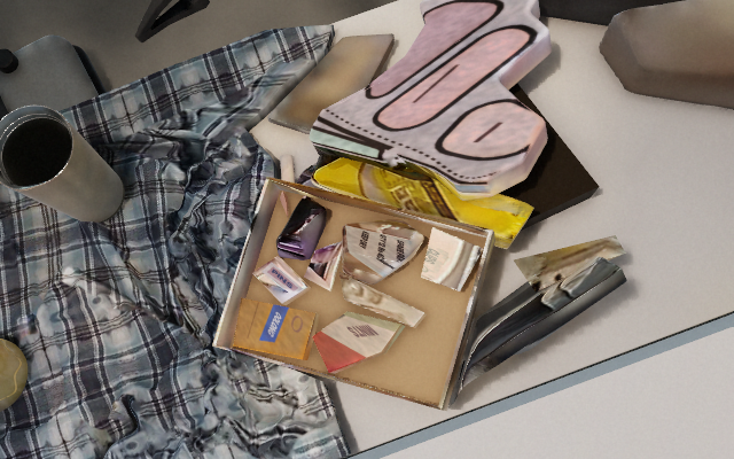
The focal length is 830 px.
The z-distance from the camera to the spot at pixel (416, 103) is 35 inches.
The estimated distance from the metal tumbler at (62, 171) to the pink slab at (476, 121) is 16 inches.
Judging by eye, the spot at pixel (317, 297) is 35 inches from the camera.
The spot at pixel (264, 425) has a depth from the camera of 34 inches.
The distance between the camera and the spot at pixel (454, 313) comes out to 33 inches.
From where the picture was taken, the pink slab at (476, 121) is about 34 inches away.
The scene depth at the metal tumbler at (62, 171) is 31 inches.
